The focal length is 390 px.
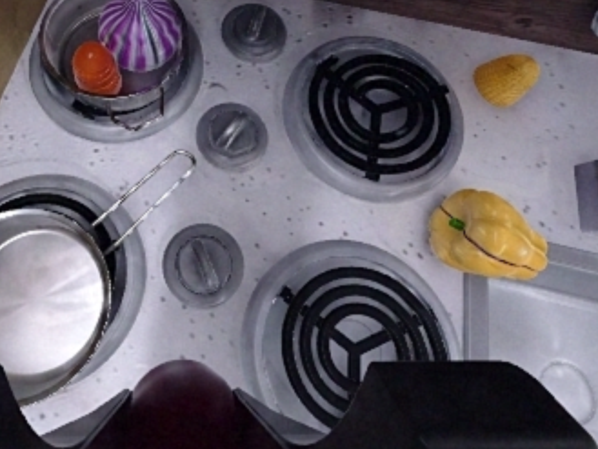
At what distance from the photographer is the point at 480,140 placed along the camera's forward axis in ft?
1.099

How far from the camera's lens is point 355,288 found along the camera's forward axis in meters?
0.267

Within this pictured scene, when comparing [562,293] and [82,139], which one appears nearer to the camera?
[82,139]

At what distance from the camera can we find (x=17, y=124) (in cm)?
23.2

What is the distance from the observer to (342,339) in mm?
267

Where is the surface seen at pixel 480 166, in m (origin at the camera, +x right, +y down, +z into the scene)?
(0.123, -0.050, 0.331)

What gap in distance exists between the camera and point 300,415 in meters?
0.259

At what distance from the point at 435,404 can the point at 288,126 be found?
9.97 inches

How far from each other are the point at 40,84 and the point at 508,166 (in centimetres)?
34.8

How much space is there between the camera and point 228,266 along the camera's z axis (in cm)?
25.3

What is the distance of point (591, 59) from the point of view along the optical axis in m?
0.379

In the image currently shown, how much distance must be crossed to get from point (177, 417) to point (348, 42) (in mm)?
281

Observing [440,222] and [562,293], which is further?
[562,293]

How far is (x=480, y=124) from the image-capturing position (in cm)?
33.8

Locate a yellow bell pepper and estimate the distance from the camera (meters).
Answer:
(475, 215), 0.268 meters

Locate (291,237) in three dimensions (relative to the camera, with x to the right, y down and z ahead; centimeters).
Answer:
(-1.1, 0.5, 28.0)

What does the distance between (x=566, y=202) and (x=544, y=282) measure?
0.073 metres
